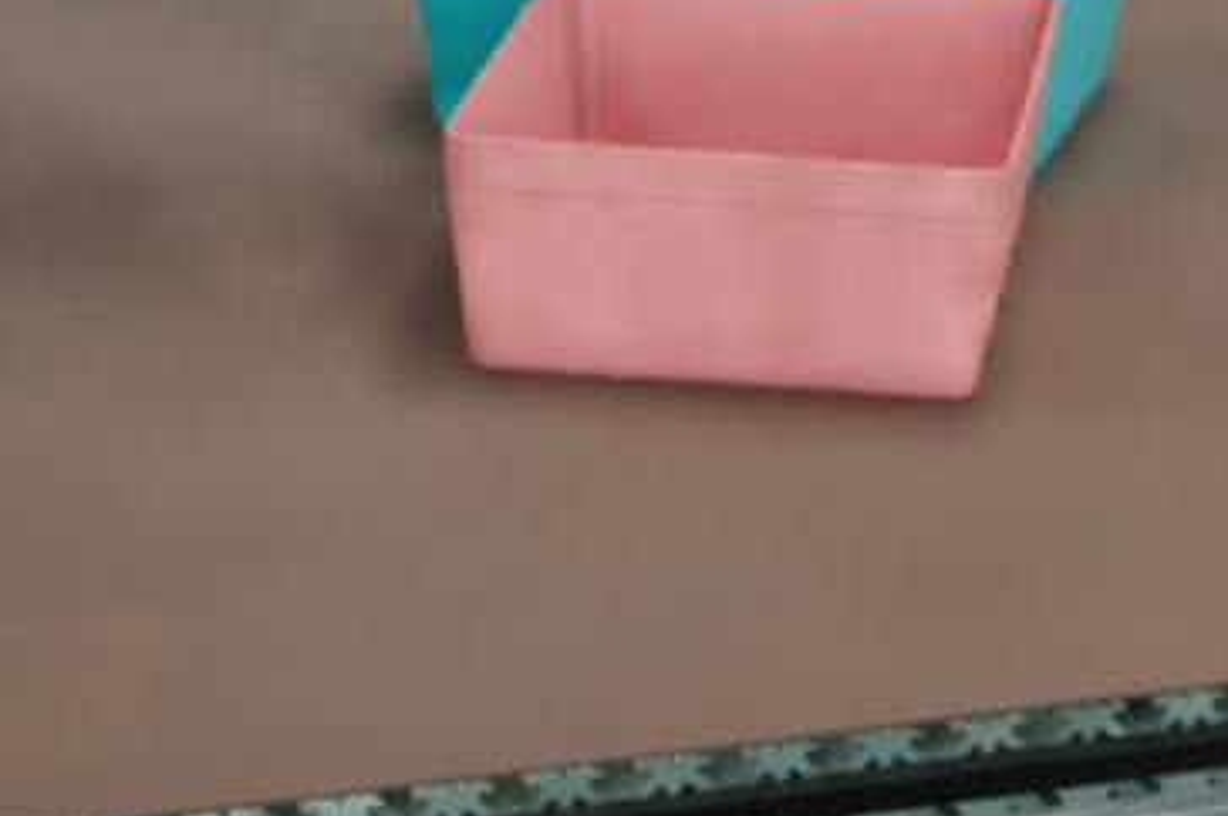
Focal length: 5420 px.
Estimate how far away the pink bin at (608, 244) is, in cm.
225.2
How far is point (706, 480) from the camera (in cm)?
217.1
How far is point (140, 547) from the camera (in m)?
2.058
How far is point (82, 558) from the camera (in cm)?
204.4
